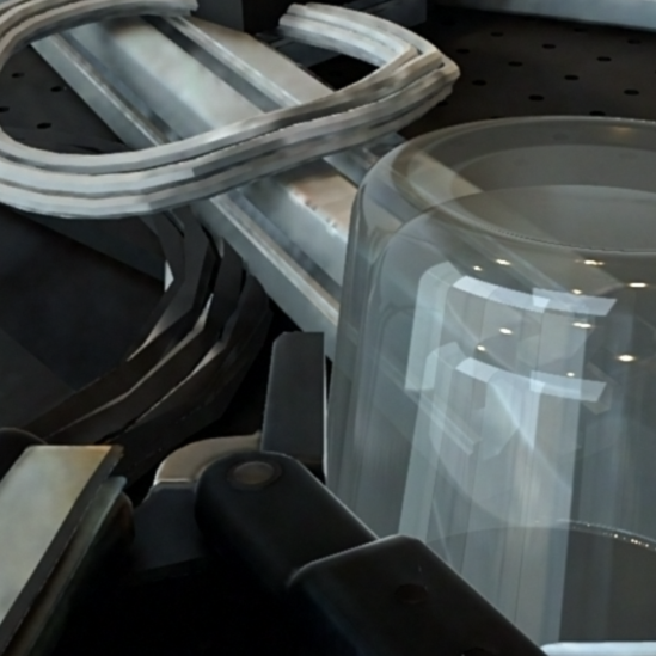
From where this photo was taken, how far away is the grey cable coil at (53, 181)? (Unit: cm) Estimated at 26.8 cm.
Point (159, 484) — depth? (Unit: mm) I'd say 126 mm.
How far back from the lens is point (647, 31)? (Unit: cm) 46.7 cm from the camera.
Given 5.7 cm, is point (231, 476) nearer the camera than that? no
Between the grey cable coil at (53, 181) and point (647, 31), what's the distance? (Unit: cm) Roughly 29.7 cm in a straight line.
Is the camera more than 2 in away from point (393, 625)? yes
